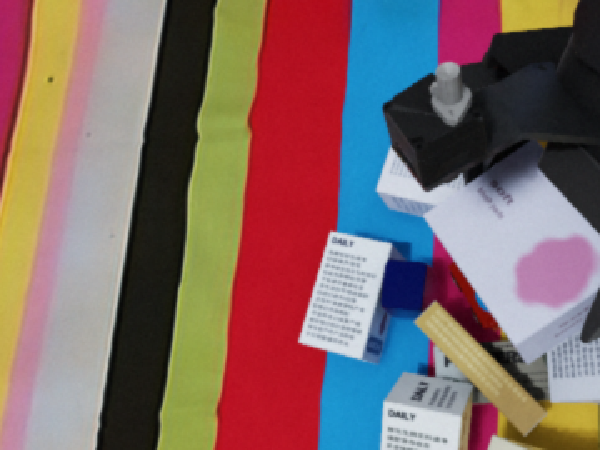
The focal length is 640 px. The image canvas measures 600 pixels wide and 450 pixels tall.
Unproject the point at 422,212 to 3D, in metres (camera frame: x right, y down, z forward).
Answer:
(0.078, -0.008, 0.391)

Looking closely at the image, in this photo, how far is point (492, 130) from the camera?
212mm

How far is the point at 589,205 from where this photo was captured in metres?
0.226

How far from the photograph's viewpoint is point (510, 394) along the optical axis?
30.9 cm

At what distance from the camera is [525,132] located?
20.8 cm

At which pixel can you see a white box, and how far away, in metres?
[439, 435], 0.306 metres

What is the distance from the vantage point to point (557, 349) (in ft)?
1.035

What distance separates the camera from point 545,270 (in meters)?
0.283

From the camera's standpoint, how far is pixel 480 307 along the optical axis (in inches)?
14.04

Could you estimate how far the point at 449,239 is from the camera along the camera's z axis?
1.032 ft

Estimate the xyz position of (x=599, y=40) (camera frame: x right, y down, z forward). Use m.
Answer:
(0.101, -0.062, 0.204)

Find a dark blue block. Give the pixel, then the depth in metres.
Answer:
(410, 287), 0.343 metres
